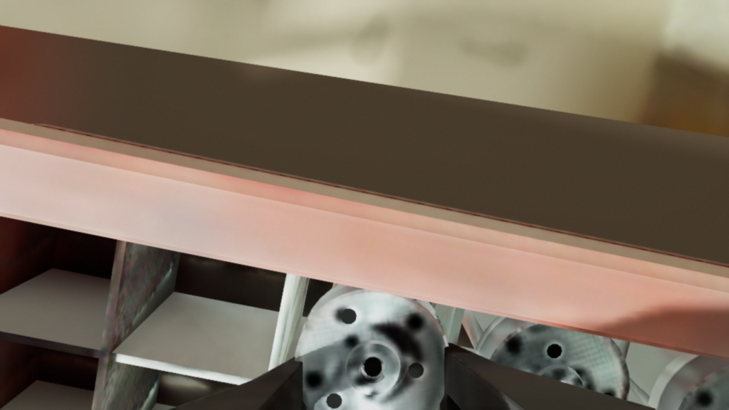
Operator: Please tell me the depth of the surface at 122,260 as seen from the camera. [centimeters]
Robot: 19 centimeters
Operator: How far off is the surface at 673,314 from whoever took this picture (centimeters)?
Robot: 13 centimeters
Operator: In this image, is the surface at 358,308 over 20 centimeters away from the camera? (yes/no)
Robot: no
Operator: How much more distant than the surface at 364,377 is the surface at 327,283 (centimeters)?
Robot: 10 centimeters
Operator: Report the depth value at the surface at 408,208. [centimeters]
Robot: 14 centimeters
Operator: Quick one: depth of the surface at 137,256 (centimeters)?
Robot: 20 centimeters
Operator: What distance is there between the surface at 327,283 and the surface at 408,208 (centimeters)?
Robot: 12 centimeters
